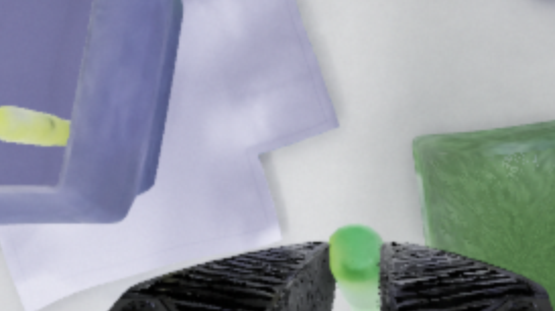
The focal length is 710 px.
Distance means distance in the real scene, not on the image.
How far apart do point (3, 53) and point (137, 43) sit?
0.290ft

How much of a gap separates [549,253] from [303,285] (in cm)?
25.6

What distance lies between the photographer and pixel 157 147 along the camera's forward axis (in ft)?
1.248

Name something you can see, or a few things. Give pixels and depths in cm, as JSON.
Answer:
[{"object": "yellow marker", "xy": [5, 122], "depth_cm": 25.2}]

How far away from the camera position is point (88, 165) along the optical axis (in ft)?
1.003

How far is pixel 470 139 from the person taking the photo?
0.335 meters

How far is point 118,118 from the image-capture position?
12.54 inches

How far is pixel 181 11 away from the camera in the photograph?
388mm

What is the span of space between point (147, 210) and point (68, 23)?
11.0 centimetres

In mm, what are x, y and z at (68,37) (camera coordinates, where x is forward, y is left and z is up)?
(406, 109, 63)

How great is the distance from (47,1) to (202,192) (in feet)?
0.412

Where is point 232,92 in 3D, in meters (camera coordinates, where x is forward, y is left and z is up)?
(0.384, 0.022, 0.033)

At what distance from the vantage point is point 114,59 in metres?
0.312

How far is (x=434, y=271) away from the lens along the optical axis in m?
0.121

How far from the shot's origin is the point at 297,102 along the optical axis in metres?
0.375
